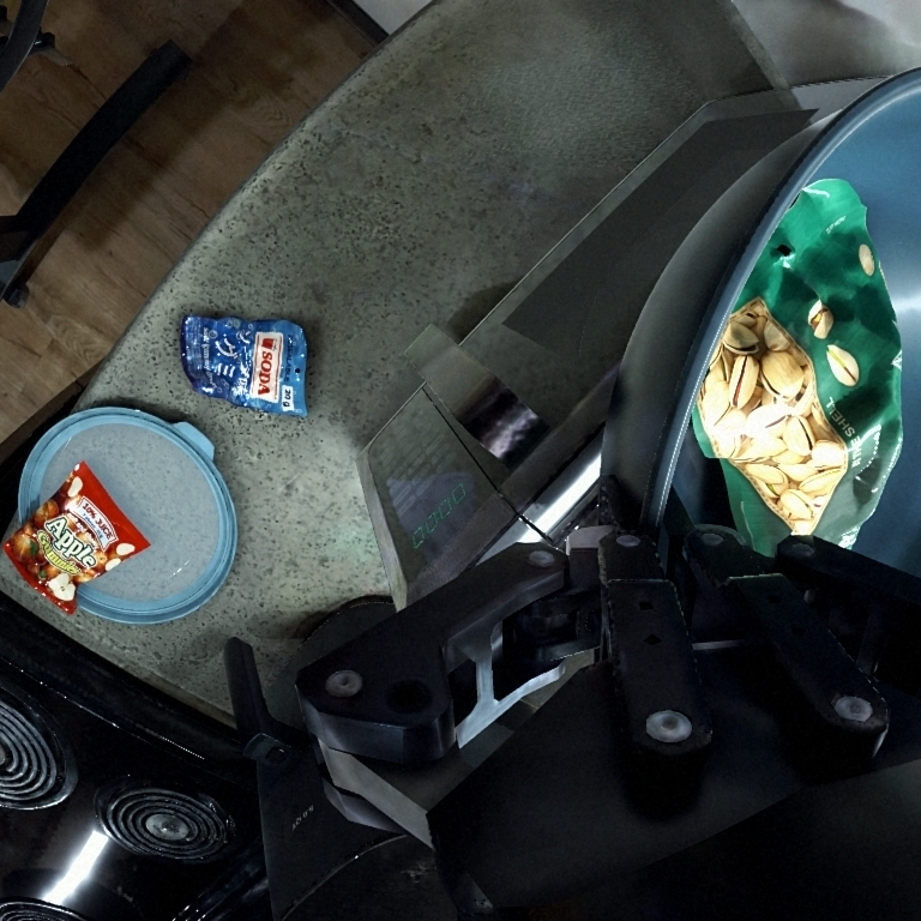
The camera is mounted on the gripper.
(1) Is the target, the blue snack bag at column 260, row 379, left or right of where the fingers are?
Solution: left
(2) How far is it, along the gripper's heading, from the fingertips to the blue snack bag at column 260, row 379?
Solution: around 34.3 centimeters
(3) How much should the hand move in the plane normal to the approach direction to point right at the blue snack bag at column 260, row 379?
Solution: 25.3 centimeters to the left; 3.8 centimeters down
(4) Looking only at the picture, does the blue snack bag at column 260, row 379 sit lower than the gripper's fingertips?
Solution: no
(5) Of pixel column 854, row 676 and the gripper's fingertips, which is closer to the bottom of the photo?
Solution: pixel column 854, row 676
